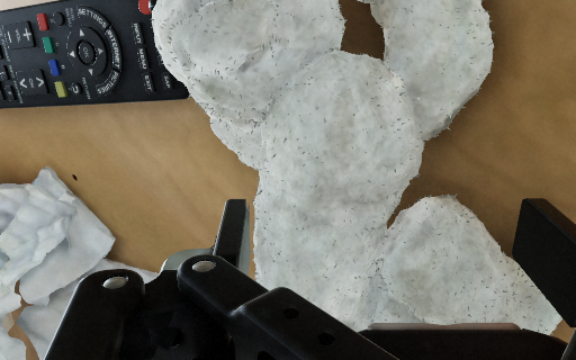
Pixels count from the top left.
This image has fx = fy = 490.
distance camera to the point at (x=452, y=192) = 21.0 centimetres
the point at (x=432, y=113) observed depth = 16.7 centimetres
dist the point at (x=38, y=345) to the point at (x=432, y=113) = 26.3 centimetres
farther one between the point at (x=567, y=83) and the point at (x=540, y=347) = the point at (x=567, y=83)
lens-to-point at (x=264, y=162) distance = 16.9 centimetres
